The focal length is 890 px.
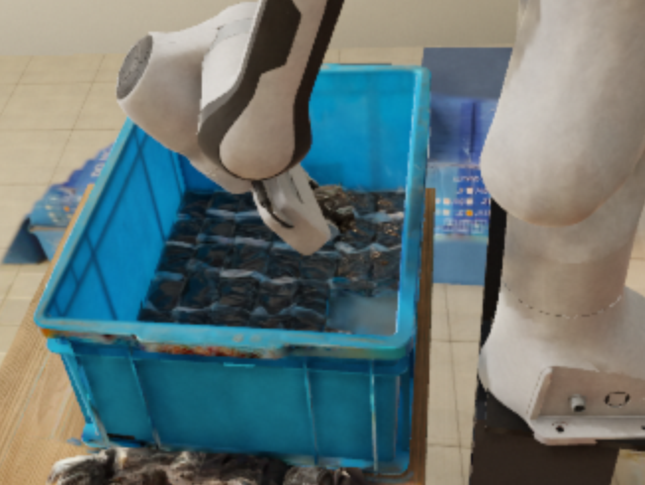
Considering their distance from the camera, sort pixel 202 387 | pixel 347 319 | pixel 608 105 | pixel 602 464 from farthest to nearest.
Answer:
pixel 347 319 > pixel 202 387 > pixel 602 464 > pixel 608 105

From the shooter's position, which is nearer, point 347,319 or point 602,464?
point 602,464

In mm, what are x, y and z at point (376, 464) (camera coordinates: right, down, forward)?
(62, 264, 1078)

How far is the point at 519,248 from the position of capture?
0.83 metres

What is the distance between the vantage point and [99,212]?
1.13 metres

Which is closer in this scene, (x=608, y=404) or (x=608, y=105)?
(x=608, y=105)

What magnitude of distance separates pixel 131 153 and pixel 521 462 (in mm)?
654

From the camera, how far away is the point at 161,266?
1.35 meters

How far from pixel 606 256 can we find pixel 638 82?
0.19 meters

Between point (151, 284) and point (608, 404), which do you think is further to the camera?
point (151, 284)

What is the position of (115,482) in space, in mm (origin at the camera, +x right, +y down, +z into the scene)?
(-243, 281, 1027)

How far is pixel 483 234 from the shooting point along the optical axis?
2.28 m

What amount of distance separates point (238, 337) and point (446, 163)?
1.33 metres

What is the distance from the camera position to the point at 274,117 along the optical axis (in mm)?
742

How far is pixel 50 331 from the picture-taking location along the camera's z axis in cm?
97.4

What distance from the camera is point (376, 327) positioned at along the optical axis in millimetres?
1264

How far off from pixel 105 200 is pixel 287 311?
0.30m

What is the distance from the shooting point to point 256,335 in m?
0.94

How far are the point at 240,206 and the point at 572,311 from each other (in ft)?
2.35

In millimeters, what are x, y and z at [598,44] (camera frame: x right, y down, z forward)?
(190, -138, 650)

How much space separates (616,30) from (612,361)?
13.84 inches

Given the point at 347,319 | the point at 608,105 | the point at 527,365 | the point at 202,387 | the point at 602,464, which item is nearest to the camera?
the point at 608,105

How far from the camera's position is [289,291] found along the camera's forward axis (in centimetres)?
129.4
